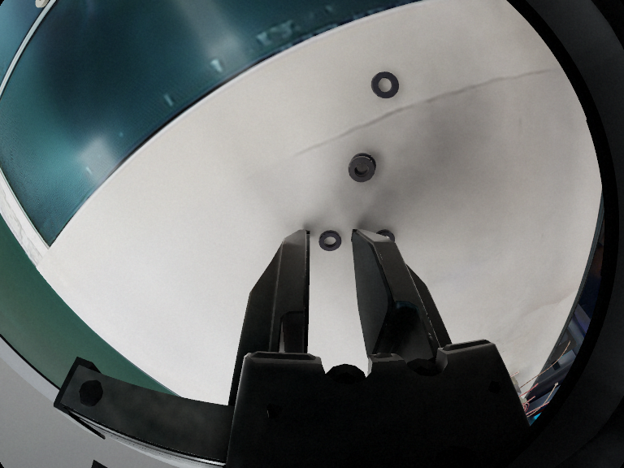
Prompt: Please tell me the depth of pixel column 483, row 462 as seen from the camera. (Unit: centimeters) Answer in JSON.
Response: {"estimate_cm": 1.6}

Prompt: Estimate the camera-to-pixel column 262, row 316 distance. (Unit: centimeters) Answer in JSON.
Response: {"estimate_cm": 6.3}

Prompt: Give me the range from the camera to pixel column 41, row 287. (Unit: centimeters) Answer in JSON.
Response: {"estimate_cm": 14.2}

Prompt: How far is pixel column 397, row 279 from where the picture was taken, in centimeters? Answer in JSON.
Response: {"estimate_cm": 6.4}

